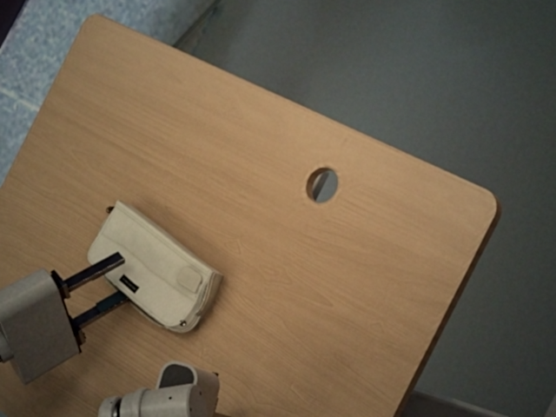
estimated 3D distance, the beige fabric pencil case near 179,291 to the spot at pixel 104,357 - 0.6 ft.
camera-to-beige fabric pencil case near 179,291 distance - 6.0 ft.
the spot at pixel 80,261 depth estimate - 6.5 ft.
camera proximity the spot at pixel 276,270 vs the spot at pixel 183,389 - The spot at pixel 183,389.
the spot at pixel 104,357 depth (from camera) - 6.3 ft.
